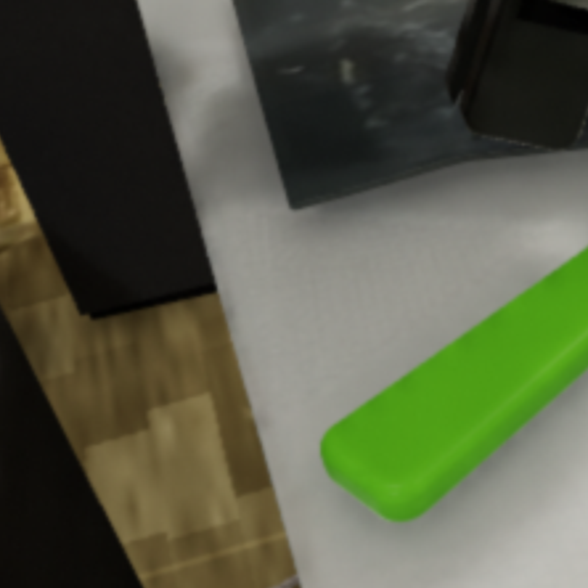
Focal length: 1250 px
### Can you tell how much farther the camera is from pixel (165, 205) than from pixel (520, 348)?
My estimate is 31.1 inches.

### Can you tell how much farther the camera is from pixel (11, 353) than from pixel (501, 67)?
My estimate is 5.6 inches.

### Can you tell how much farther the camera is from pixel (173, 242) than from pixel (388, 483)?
My estimate is 32.5 inches.

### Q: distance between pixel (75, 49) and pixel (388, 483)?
30.2 inches or so.

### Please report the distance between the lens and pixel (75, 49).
About 35.4 inches from the camera.

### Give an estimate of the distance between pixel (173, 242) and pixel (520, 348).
About 32.4 inches apart.

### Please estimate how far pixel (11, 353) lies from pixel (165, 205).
About 24.7 inches apart.

